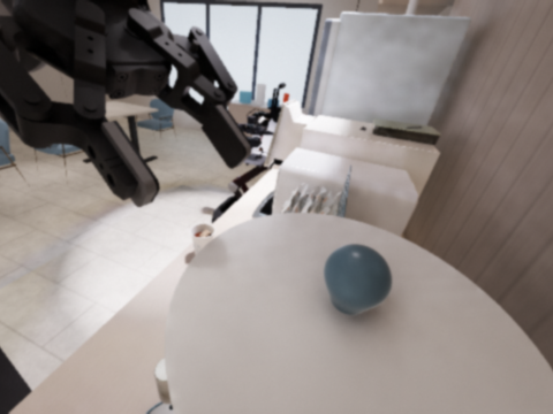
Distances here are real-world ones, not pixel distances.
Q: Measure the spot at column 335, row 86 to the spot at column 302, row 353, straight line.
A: Around 101.3 cm, point to point.
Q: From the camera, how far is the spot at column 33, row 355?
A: About 119.6 cm.
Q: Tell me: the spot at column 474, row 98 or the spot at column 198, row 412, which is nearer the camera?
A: The spot at column 198, row 412 sits closer.
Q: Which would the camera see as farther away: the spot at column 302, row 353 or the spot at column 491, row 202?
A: Looks like the spot at column 491, row 202.
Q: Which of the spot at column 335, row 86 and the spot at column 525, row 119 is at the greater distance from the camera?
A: The spot at column 335, row 86, it's more distant.
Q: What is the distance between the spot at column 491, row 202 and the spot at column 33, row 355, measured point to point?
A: Somewhere around 197.1 cm.
